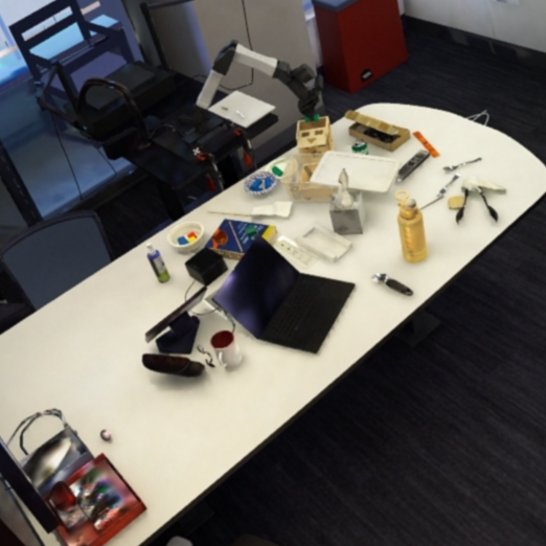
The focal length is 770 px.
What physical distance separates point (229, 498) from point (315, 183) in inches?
52.53

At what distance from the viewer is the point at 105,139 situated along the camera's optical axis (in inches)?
145.66

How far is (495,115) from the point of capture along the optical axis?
4638 millimetres

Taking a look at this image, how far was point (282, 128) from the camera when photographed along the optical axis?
15.928 ft

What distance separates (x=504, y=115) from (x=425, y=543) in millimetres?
2772

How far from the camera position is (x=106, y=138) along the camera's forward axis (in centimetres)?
370.5

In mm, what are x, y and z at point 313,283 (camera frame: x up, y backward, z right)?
(-41, -2835, 149)

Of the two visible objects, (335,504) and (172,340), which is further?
(335,504)

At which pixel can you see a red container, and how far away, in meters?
(349, 18), 4.898 meters

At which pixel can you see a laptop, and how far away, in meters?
[275, 306], 2.783 meters

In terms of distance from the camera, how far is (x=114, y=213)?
4.818 meters

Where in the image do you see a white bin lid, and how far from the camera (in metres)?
(362, 168), 3.099 metres

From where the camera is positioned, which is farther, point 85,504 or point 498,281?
point 498,281

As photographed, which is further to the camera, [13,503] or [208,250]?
[208,250]

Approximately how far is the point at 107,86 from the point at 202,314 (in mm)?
1189

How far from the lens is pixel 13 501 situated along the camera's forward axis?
7.943 ft

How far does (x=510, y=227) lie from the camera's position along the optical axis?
285.5cm

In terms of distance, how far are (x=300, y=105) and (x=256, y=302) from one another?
1000 mm

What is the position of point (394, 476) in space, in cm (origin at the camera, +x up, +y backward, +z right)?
(-80.9, -304.7, 48.5)

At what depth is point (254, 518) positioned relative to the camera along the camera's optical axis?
3.057 metres
